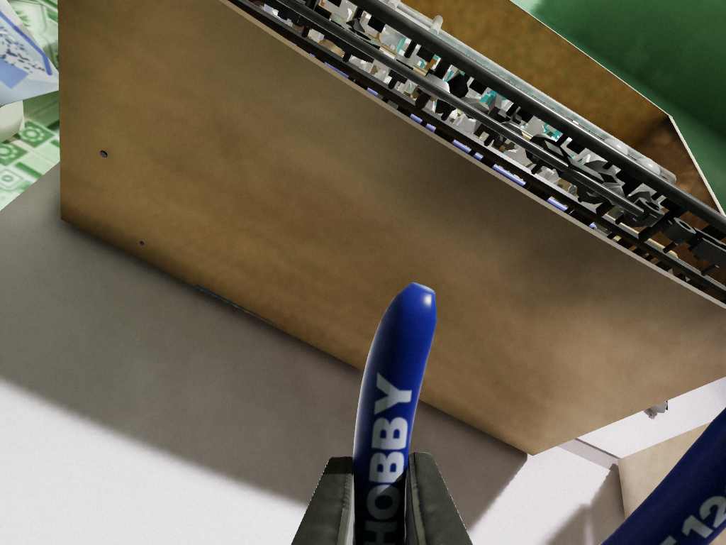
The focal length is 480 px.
From the camera, how far is the blue nippers near (384, 457), in centimetres? Leave out the unit.
Answer: 8.6
From the camera, how far is the dark grey runner near (594, 189), in centimetres? Leave out the unit.
Answer: 15.9
From the camera, how far is pixel (90, 46), in centimetres? Leave out the unit.
Answer: 17.8
From the camera, how far is pixel (507, 3), in centimetres? Leave out the unit.
Answer: 31.5
From the camera, how far is pixel (589, 383), in centimetres? Leave out the unit.
Answer: 23.7
